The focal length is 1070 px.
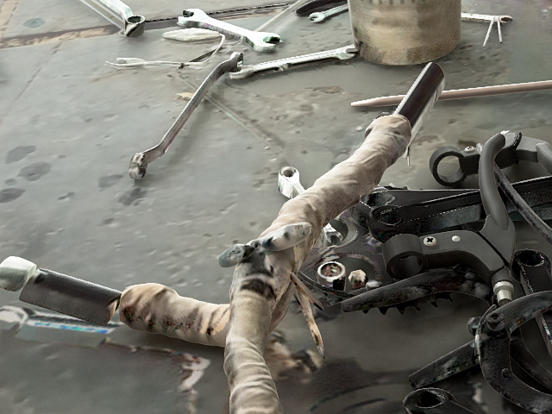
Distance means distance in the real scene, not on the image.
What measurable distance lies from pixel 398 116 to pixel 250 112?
0.228m

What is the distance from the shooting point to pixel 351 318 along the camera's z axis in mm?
763

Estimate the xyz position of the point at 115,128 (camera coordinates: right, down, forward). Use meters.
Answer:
(-0.155, -0.076, 1.036)

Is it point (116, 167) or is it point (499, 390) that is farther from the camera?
point (116, 167)

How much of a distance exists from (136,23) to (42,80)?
0.125 meters

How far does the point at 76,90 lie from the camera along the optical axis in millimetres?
1113

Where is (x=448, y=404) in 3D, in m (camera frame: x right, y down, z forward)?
(0.104, 0.119, 0.647)

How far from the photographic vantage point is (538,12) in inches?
44.21

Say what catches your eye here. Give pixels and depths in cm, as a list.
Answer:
- silver wrench [285,187]: 89.8 cm
- brake lever [467,247]: 74.9 cm
- handlebar [272,260]: 69.1 cm
- black bicycle component [377,291]: 74.0 cm
- spanner [306,61]: 108.4 cm
- caliper brake [490,348]: 68.4 cm

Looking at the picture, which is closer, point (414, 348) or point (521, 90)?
point (414, 348)

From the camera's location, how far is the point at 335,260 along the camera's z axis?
82.1cm

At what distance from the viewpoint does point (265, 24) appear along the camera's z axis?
3.888 ft

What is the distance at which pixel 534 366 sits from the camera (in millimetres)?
683

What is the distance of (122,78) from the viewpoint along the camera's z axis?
112.2cm

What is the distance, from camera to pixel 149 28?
1217mm

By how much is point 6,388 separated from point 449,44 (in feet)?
1.829

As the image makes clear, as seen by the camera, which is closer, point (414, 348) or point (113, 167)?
point (414, 348)

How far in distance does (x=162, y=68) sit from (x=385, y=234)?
429 mm
